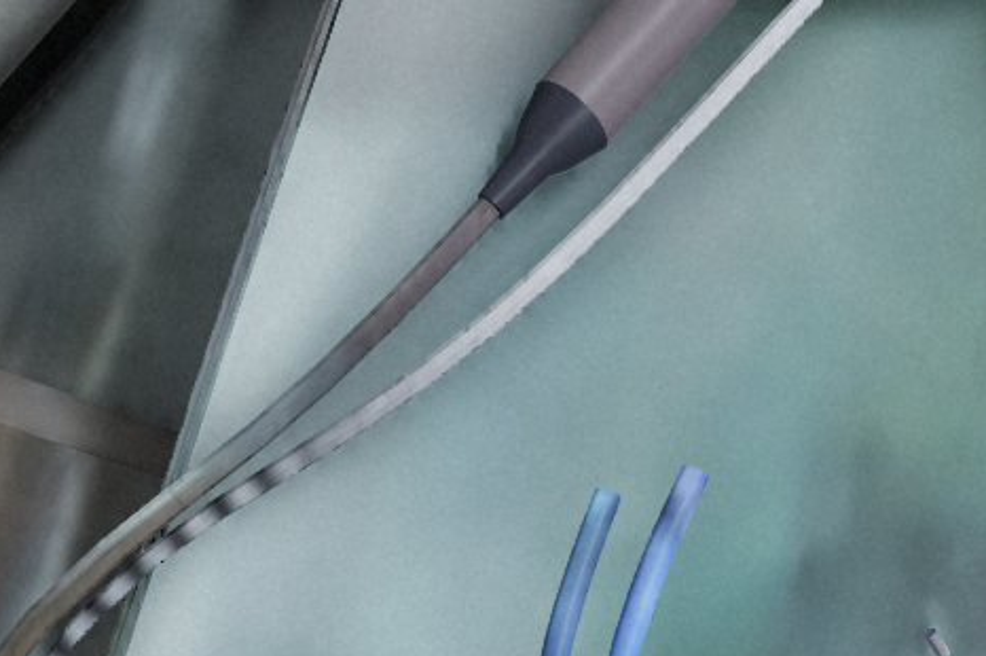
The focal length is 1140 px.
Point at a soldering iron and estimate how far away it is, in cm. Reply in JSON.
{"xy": [582, 85], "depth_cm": 17.7}
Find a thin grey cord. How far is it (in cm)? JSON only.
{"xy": [574, 246], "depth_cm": 18.3}
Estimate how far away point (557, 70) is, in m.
0.179
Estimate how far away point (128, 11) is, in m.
0.886
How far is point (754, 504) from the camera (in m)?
0.207
